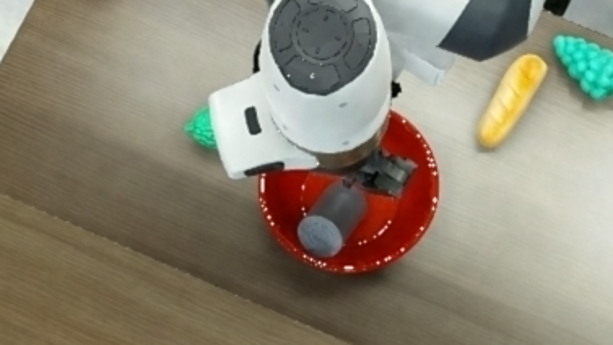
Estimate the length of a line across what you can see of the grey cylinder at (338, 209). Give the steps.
Physical size ≈ 7.2 cm
Endpoints: (309, 250), (356, 187)
Apparent size = √((356 - 309)² + (250 - 187)²) = 79 px
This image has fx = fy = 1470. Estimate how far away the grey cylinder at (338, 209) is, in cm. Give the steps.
Distance = focal length · physical size / apparent size = 1470 · 7.2 / 79 = 134.0 cm
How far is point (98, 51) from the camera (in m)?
1.387
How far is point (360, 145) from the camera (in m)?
1.040
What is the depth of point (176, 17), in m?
1.400
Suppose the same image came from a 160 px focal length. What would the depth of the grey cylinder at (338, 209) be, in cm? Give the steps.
Distance = focal length · physical size / apparent size = 160 · 7.2 / 79 = 14.6 cm
